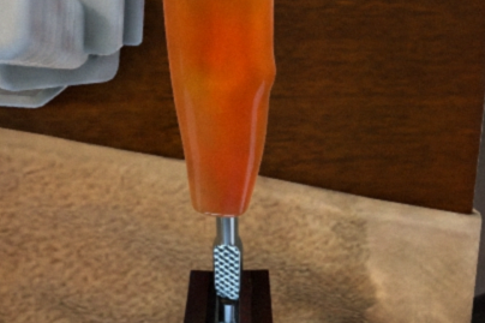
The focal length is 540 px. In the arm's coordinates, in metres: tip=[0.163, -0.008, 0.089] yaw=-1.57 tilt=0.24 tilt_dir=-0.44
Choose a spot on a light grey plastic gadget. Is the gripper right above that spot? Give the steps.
Light grey plastic gadget: pixel (31, 11)
Where the gripper would land: (209, 149)
Offset right in the image ~ -0.048 m
Offset up in the image ~ 0.071 m
Image right, in the arm's axes = (cos(yaw), sin(yaw)) = (cos(-1.57), sin(-1.57)) = (0.001, -1.000)
Image up, in the arm's axes = (-sin(yaw), cos(yaw)) = (1.000, 0.001)
Move = offset right * image right + offset up * image up = -0.048 * (0.001, -1.000) + 0.071 * (1.000, 0.001) = (0.071, 0.048) m
Goal = tip + move = (0.163, -0.008) + (0.071, 0.048) = (0.234, 0.040) m
Length of the move = sqrt(0.071**2 + 0.048**2) = 0.086 m
Lined up (within 0.02 m)? 0.086 >= 0.02, so no
